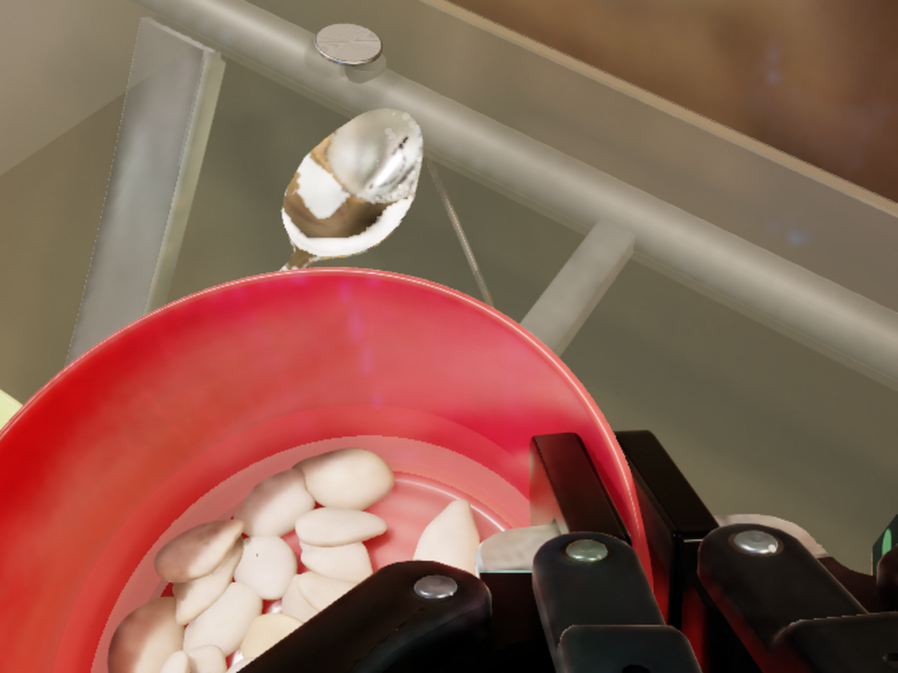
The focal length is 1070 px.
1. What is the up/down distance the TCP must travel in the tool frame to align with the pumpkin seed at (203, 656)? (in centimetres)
4.4 cm down.
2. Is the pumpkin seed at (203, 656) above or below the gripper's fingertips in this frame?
Below.
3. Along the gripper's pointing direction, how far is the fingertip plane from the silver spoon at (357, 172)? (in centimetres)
23.8 cm.
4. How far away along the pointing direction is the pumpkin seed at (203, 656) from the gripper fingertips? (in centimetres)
2.1 cm.
